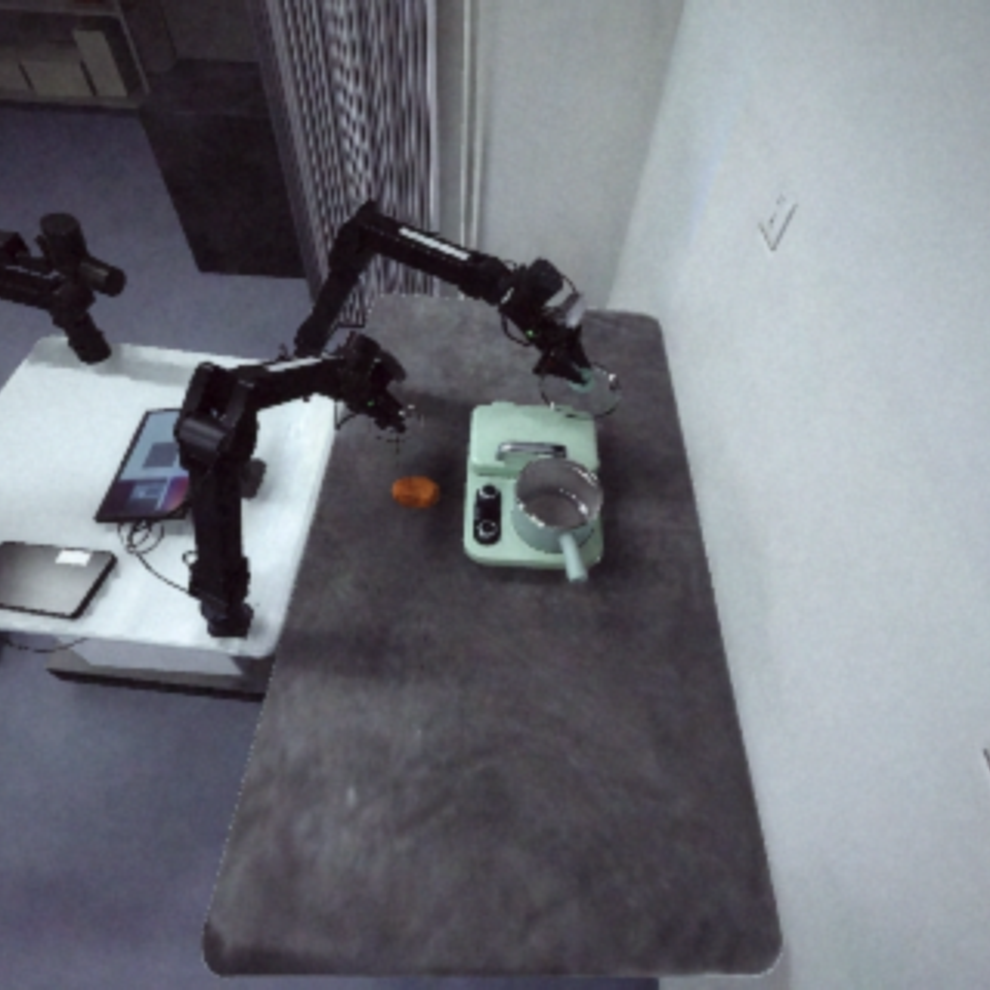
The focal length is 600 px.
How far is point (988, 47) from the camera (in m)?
0.579
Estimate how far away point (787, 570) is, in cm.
88.8
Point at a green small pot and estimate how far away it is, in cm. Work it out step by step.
Position in the image: (558, 521)
Edges: (545, 553), (565, 458)
Size in pixels = √((565 − 545)² + (553 − 458)²) = 97 px
Physical size ≈ 18.5 cm
Depth = focal length × physical size ÷ size in pixels = 600 × 18.5 ÷ 97 = 114.4 cm
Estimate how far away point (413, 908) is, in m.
0.821
